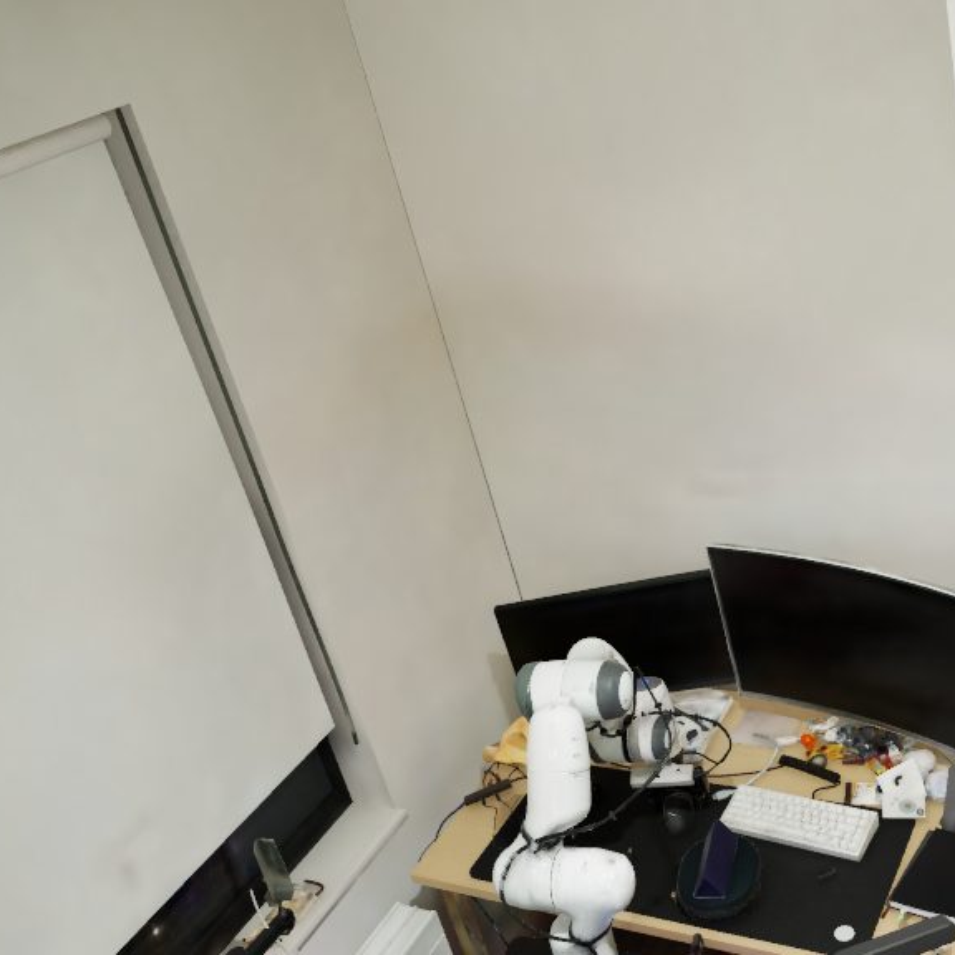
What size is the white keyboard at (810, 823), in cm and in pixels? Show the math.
True span ~ 32.2 cm
Endpoints: (728, 805), (871, 837)
Span in pixels = sqrt((871 - 728)**2 + (837 - 805)**2) = 147 px
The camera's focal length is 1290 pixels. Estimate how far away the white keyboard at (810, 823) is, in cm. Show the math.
Depth = focal length * true span / span in pixels = 1290 * 32.2 / 147 = 282.6 cm
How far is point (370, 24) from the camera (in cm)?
287.6
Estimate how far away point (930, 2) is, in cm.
232.4
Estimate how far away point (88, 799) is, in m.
2.426
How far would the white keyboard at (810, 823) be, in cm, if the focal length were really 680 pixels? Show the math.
Depth = focal length * true span / span in pixels = 680 * 32.2 / 147 = 149.0 cm
